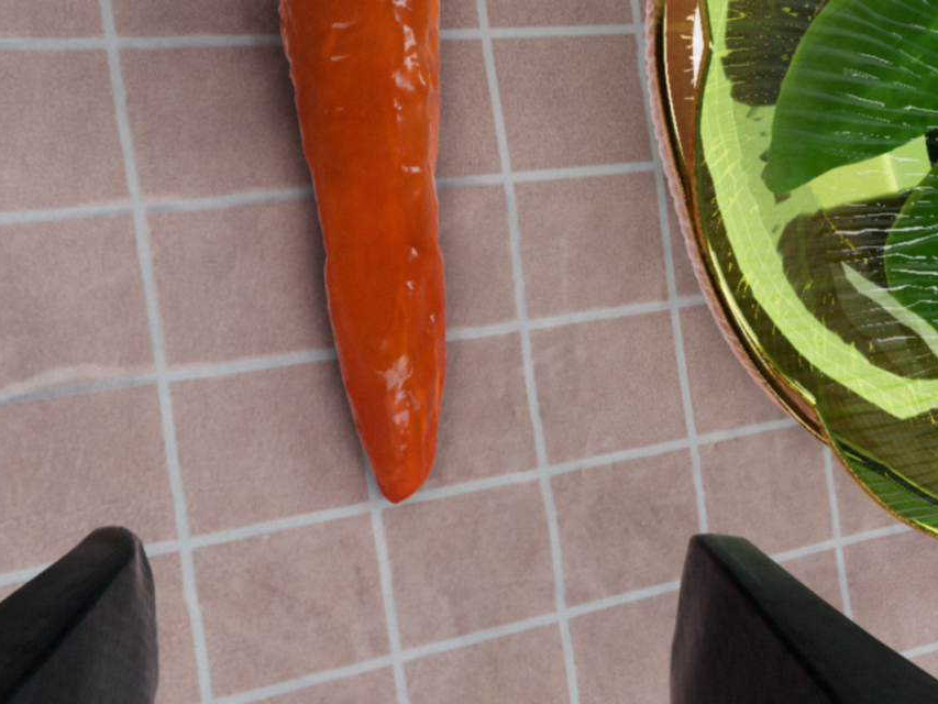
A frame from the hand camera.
Question: Check which is nearer my gripper tips — the orange carrot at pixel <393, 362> or the spot at pixel <127, 67>.
A: the orange carrot
B: the spot at pixel <127, 67>
Answer: A

Question: can u tell if the spot at pixel <633, 343> is left or right of gripper
A: left
B: right
Answer: B

Question: So how far away from us is the spot at pixel <633, 343> in this picture?
A: 19.2 cm
B: 8.7 cm
C: 28.6 cm
D: 12.9 cm
Answer: C

